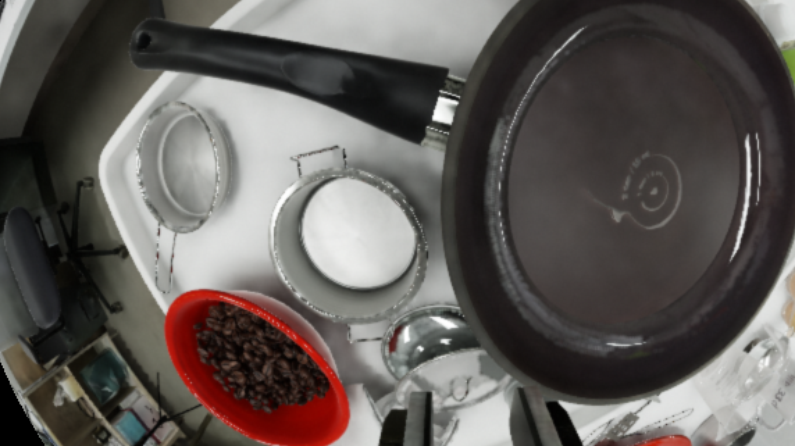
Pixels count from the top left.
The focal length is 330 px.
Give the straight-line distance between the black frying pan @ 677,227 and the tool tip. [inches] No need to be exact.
9 in
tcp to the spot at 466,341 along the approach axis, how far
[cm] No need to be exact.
13 cm
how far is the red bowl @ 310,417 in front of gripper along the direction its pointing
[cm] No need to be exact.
11 cm
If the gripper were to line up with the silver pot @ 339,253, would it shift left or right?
left
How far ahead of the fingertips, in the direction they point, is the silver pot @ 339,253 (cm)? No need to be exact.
13 cm
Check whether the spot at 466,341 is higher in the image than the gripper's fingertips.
yes
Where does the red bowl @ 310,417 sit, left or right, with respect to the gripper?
left
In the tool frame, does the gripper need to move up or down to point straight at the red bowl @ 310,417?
down
